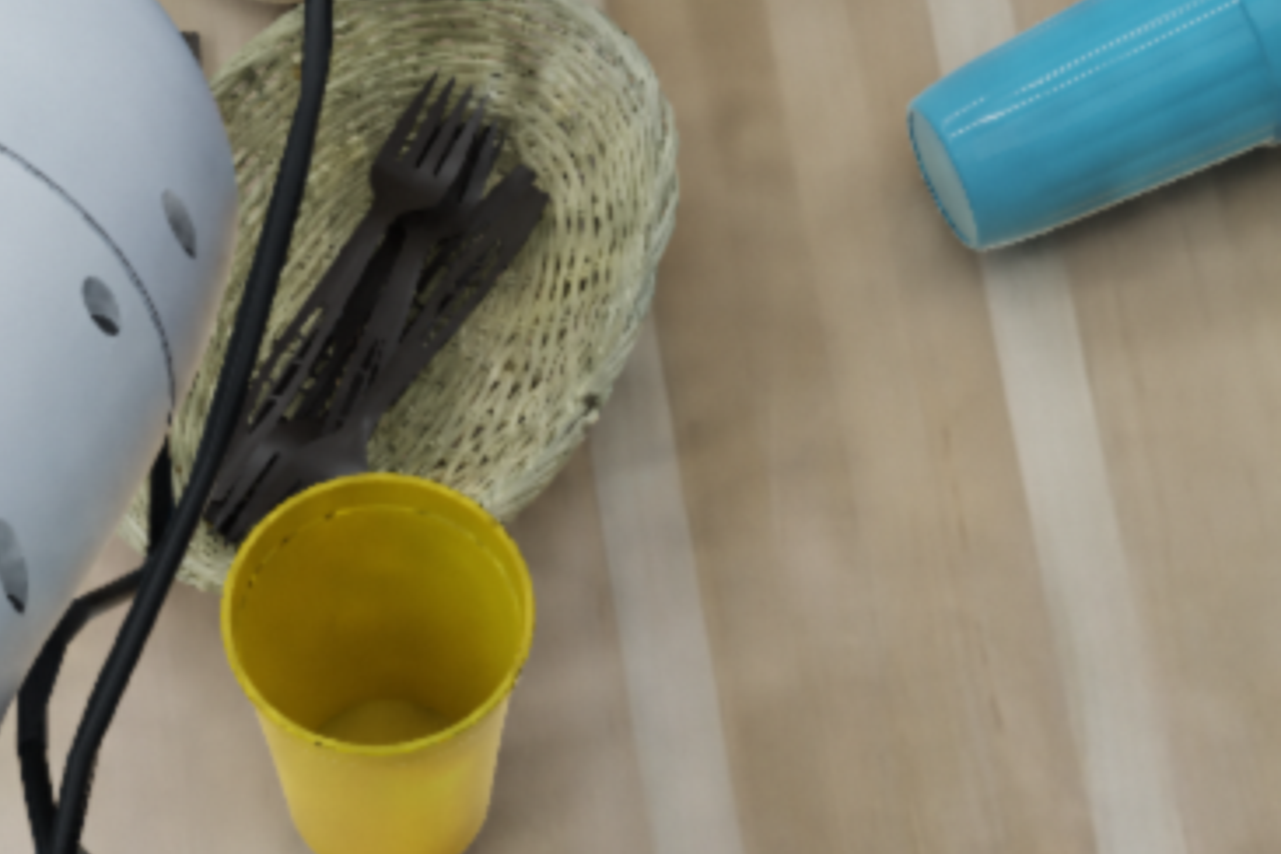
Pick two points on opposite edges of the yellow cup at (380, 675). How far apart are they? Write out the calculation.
Real size ≈ 8.2 cm
Endpoints: (220, 633), (507, 709)
Size in pixels = √((507 − 220)² + (709 − 633)²) = 297 px
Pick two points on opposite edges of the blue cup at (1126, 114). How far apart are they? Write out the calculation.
Real size ≈ 6.3 cm
Endpoints: (1064, 8), (1165, 181)
Size in pixels = √((1165 − 1064)² + (181 − 8)²) = 200 px
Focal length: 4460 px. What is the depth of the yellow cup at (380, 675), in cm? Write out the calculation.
Distance from the camera = focal length × real size / size in pixels = 4460 × 8.2 / 297 = 123.1 cm
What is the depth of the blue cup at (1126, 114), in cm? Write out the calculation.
Distance from the camera = focal length × real size / size in pixels = 4460 × 6.3 / 200 = 140.5 cm
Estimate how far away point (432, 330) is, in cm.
138.0
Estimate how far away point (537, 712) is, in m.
1.356
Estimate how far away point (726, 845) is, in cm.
133.7
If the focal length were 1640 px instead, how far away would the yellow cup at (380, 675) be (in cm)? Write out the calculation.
Distance from the camera = focal length × real size / size in pixels = 1640 × 8.2 / 297 = 45.3 cm
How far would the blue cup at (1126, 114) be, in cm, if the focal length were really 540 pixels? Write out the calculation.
Distance from the camera = focal length × real size / size in pixels = 540 × 6.3 / 200 = 17.0 cm
